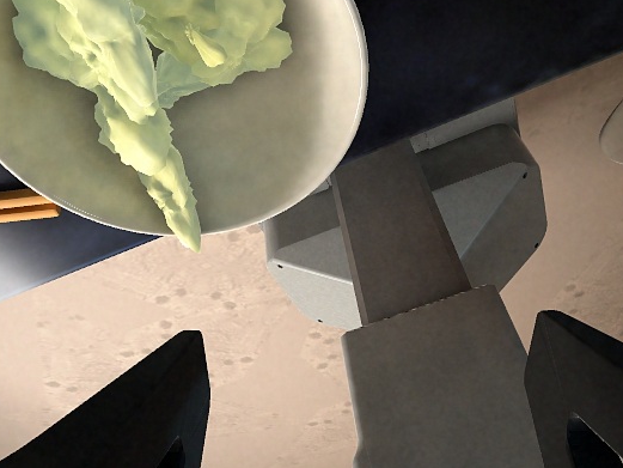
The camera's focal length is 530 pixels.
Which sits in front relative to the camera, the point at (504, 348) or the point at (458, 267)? point at (504, 348)
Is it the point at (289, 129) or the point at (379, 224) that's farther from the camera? point at (379, 224)
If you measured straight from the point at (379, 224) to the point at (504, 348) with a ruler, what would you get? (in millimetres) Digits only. 226
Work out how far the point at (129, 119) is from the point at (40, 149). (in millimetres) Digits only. 39
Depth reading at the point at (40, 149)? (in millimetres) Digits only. 198
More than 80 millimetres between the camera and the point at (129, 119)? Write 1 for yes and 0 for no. 1
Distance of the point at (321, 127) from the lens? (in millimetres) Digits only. 210
